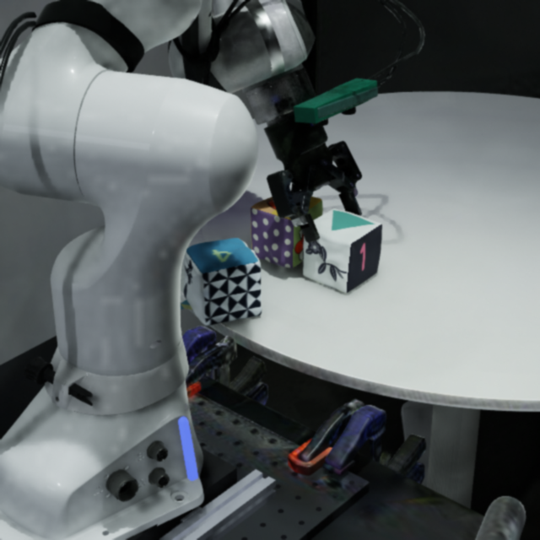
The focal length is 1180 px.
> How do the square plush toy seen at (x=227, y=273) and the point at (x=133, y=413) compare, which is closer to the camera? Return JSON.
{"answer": "point at (x=133, y=413)"}
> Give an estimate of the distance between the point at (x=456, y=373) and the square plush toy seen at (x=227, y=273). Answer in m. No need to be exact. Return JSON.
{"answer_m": 0.3}
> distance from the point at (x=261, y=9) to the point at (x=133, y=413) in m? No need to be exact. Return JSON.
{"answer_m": 0.6}
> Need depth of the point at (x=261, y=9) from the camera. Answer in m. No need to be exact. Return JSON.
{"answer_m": 1.4}
